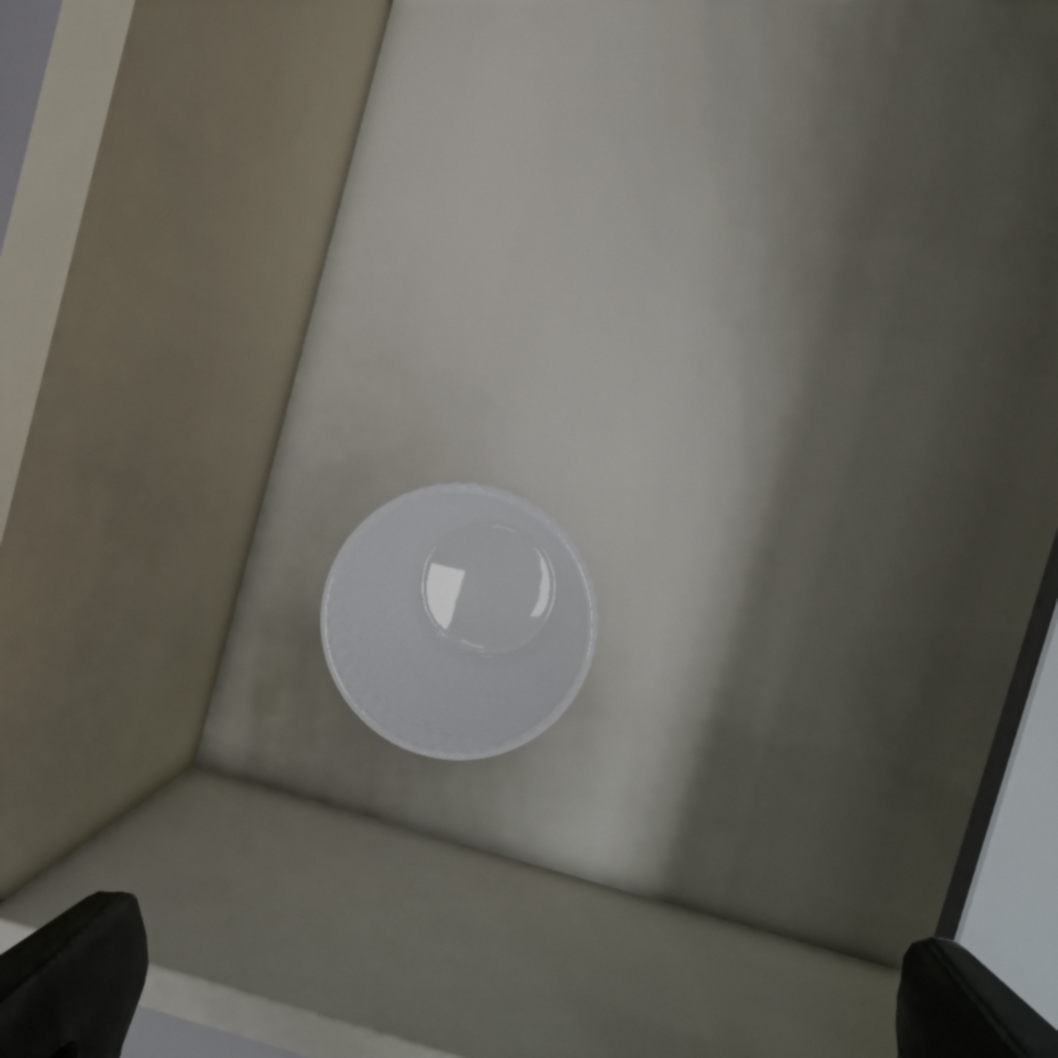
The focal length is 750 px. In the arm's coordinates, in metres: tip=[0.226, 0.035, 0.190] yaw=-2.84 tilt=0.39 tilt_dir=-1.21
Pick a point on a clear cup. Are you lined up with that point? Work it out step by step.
Clear cup: at (408, 621)
Where the gripper would land: (545, 666)
Gap right in the picture ~ -0.052 m
Gap up in the picture ~ 0.008 m
Picture right, in the arm's axes = (cos(yaw), sin(yaw)) = (cos(-2.84), sin(-2.84)) = (-0.955, -0.297)
Picture up, in the arm's axes = (-sin(yaw), cos(yaw)) = (0.297, -0.955)
Move = gap right * picture right + gap up * picture up = -0.052 * (-0.955, -0.297) + 0.008 * (0.297, -0.955) = (0.052, 0.008) m
Target = tip + move = (0.226, 0.035) + (0.052, 0.008) = (0.278, 0.043) m
Length of the move = sqrt(0.052**2 + 0.008**2) = 0.053 m
Lined up (within 0.02 m)? 0.053 >= 0.02, so no
